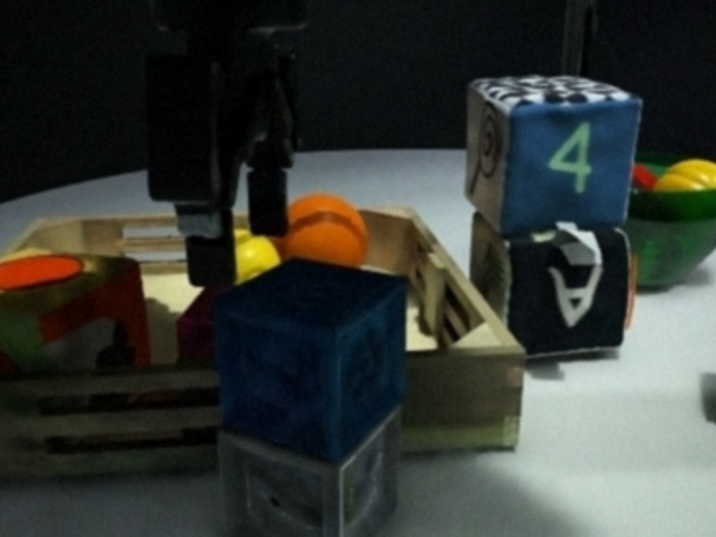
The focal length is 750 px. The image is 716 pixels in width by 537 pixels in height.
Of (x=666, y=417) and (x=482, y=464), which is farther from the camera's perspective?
(x=666, y=417)

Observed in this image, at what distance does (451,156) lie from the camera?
1084 millimetres

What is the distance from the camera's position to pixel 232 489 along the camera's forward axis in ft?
0.973

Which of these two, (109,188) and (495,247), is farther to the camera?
(109,188)

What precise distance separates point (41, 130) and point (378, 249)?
788mm

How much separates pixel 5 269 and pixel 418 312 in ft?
0.882

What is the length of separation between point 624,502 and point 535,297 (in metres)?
0.139

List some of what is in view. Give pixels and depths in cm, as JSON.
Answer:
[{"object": "blue cube", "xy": [324, 348], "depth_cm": 25.4}, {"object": "patterned cube", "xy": [555, 158], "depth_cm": 42.0}]

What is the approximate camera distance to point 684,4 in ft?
4.197

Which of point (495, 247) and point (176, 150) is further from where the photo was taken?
point (495, 247)

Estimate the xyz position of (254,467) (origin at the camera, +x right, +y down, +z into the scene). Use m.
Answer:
(-0.040, 0.077, 0.289)

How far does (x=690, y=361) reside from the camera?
464 mm

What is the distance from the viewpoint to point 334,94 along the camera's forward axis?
48.87 inches

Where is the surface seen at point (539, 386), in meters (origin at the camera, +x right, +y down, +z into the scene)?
(0.104, 0.068, 0.433)

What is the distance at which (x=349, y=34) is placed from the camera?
121.4 cm

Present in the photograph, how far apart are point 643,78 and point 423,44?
1.282ft

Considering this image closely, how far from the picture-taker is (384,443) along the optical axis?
31.0 cm

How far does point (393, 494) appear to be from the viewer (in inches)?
12.66
